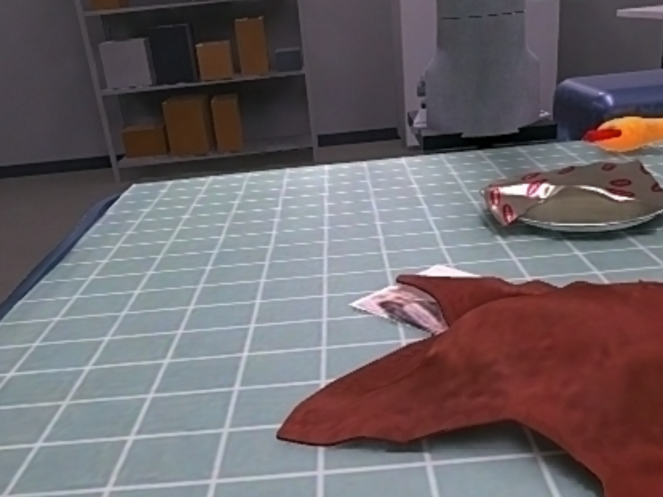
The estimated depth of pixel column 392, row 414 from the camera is 30.8 cm.
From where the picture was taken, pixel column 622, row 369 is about 28.7 cm away.
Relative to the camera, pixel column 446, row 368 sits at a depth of 32.0 cm.
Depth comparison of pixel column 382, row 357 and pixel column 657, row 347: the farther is pixel column 382, row 357.
